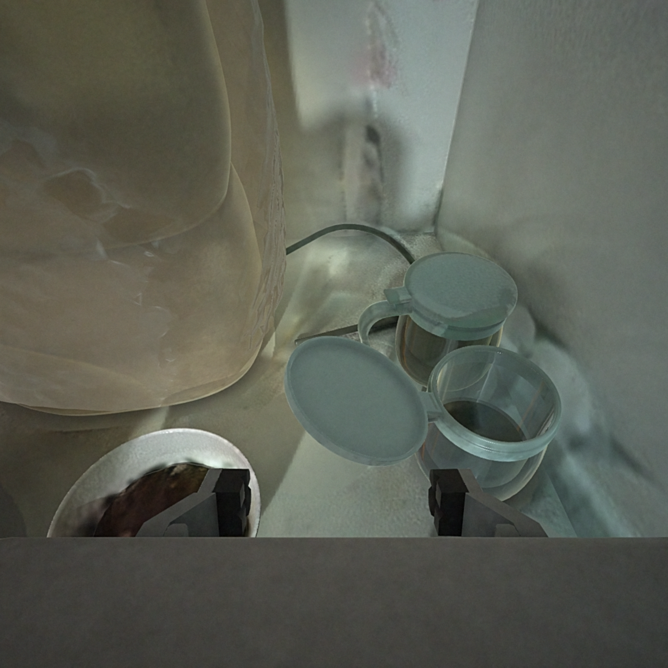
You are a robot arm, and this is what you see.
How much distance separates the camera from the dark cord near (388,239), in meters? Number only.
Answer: 0.500
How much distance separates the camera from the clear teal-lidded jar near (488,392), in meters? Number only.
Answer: 0.325
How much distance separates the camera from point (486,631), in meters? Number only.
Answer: 0.088
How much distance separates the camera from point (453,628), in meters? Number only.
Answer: 0.089
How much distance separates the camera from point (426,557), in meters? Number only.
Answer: 0.106
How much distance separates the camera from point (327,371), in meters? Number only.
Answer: 0.248
